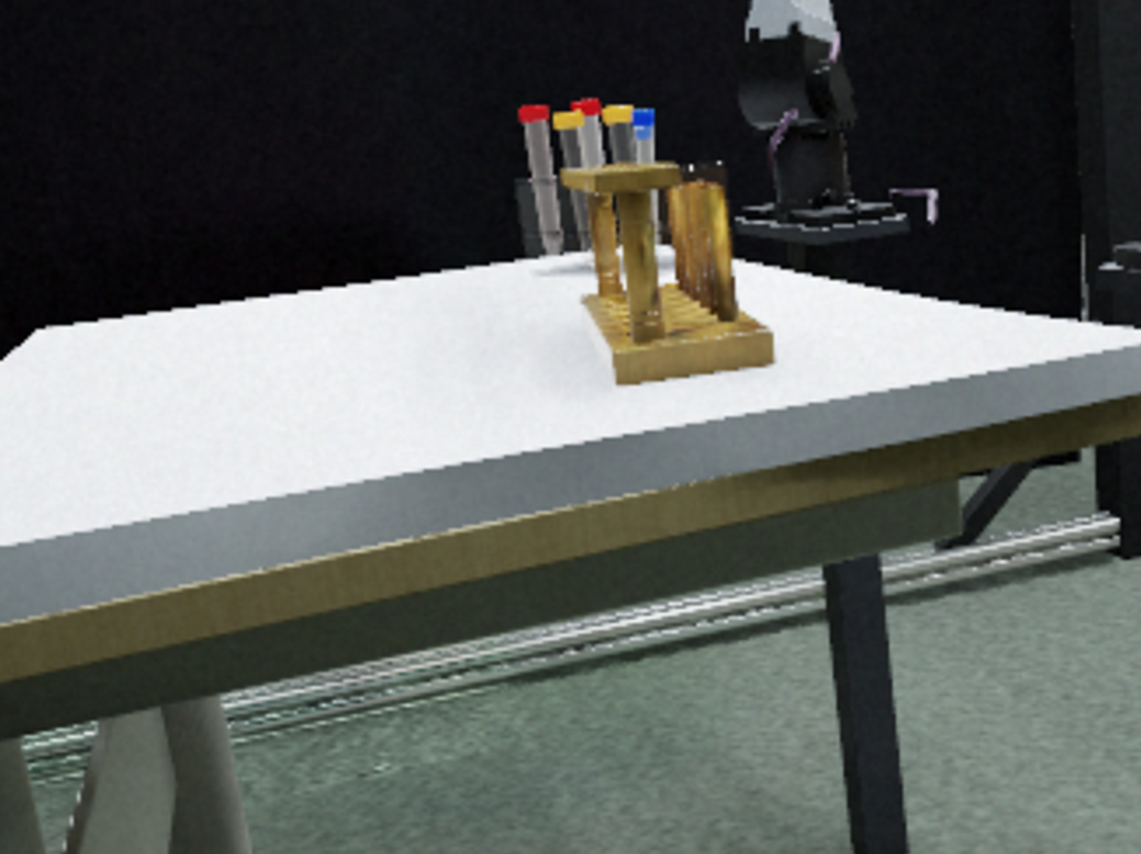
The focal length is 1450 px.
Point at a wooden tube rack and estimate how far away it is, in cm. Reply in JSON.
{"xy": [698, 306], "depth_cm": 70.2}
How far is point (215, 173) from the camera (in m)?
1.878
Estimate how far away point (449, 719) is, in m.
1.836
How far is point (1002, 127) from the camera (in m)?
2.184
